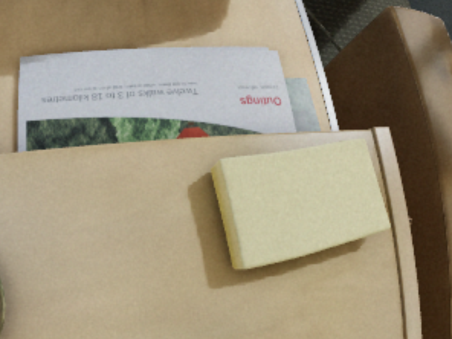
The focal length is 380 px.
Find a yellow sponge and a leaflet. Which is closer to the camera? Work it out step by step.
Yellow sponge: pixel (281, 199), depth ≈ 22.4 cm
Leaflet: pixel (307, 121), depth ≈ 30.7 cm
Compare the depths: 22.4 < 30.7
Answer: yellow sponge
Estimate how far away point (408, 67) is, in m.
0.350
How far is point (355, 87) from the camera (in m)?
0.454
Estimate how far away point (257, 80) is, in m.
0.299
